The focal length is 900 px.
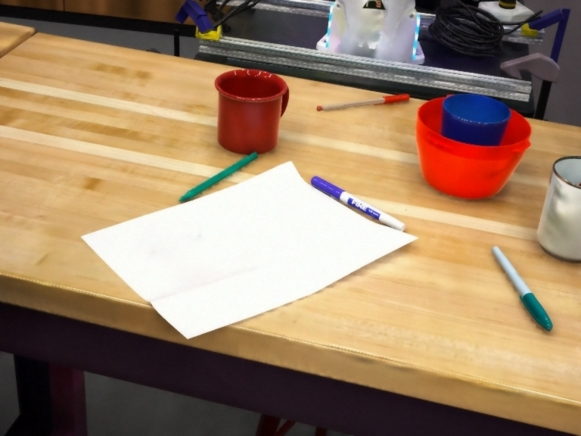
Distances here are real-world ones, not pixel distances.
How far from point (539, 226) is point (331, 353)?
0.312 m

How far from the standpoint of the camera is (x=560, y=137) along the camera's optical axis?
1259 mm

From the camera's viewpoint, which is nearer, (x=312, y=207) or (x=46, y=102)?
(x=312, y=207)

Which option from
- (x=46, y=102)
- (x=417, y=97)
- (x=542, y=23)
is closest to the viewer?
(x=46, y=102)

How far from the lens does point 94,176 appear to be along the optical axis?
1065mm

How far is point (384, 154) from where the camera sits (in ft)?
3.845

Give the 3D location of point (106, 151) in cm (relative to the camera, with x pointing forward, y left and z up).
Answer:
(112.1, 22.8, 8.3)

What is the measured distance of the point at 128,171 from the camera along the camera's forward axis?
1.083 m

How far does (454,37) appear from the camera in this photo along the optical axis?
1.599 m

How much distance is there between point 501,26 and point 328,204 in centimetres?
73.2

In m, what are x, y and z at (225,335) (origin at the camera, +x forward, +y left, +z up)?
(0.861, 0.062, -0.112)

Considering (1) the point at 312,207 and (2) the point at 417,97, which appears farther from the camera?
(2) the point at 417,97

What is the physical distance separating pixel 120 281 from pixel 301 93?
518 mm

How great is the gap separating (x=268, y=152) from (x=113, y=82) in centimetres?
29.0

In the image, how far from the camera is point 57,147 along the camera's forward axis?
111.9 centimetres

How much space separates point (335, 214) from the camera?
40.71 inches

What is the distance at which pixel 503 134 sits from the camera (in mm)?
1071

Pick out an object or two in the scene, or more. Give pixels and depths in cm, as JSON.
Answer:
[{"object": "green marker", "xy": [232, 168], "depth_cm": 109.4}, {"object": "white paper", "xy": [195, 254], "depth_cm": 94.5}, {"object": "red mug", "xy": [247, 102], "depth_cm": 109.7}, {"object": "red gray pen", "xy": [324, 107], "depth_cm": 126.5}, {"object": "large bright red cup", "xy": [492, 163], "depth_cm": 104.3}, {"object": "white green pen", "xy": [525, 290], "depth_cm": 92.1}]
